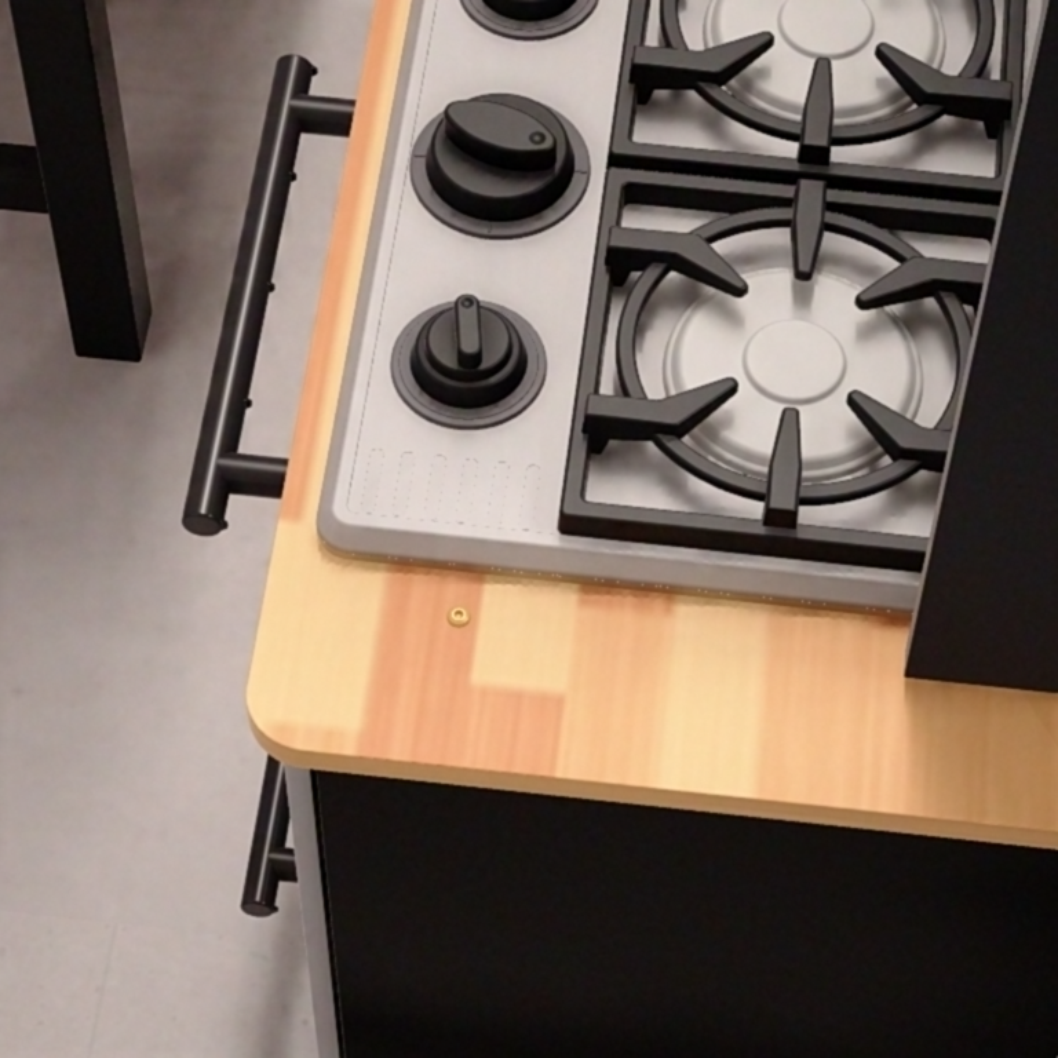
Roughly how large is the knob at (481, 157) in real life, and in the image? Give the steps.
Actual size ≈ 4.8 cm
Endpoints: (426, 157), (574, 157)
Size in pixels = 574 - 426 = 148 px
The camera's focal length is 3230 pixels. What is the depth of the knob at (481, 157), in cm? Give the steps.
Distance from the camera = focal length × actual size / size in pixels = 3230 × 4.8 / 148 = 104.8 cm
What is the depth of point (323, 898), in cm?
116.8
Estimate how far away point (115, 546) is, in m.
1.615
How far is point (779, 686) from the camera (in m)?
0.966
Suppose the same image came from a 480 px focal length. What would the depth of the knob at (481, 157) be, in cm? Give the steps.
Distance from the camera = focal length × actual size / size in pixels = 480 × 4.8 / 148 = 15.6 cm
